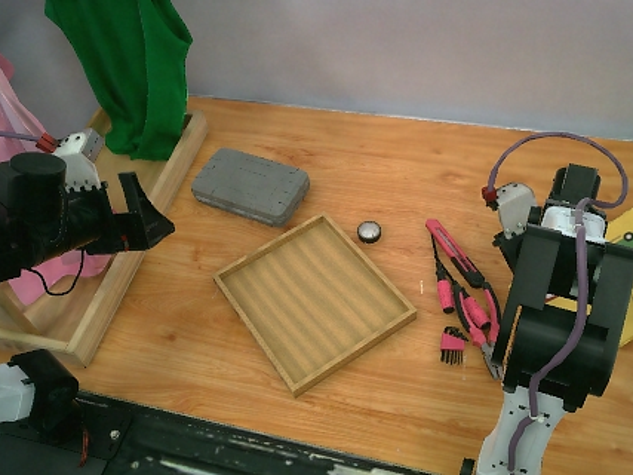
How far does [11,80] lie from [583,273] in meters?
1.081

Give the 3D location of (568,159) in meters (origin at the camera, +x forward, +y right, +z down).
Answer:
(1.169, 0.473, -0.146)

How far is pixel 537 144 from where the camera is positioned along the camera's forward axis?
1201 millimetres

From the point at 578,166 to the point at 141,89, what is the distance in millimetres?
785

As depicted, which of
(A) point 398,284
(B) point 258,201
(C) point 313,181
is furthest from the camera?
(C) point 313,181

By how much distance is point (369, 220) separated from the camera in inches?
44.17

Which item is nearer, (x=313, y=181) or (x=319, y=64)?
(x=313, y=181)

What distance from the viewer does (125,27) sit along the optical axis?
104.8 centimetres

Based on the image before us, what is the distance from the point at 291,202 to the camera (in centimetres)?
111.1

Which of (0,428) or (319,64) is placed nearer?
(0,428)

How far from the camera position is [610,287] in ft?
1.638

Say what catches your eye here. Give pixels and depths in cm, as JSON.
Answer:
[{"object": "grey tool case", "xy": [242, 183], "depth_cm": 114.0}, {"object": "wooden tray wall", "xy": [408, 306], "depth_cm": 97.3}]

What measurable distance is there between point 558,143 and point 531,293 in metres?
0.777

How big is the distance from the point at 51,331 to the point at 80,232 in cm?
35.9

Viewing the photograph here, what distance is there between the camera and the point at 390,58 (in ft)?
4.026

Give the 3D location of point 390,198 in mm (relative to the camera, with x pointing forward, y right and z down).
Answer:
(1151, 137, -73)

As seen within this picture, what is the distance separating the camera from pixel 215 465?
2.855 feet

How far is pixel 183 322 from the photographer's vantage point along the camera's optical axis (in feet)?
3.355
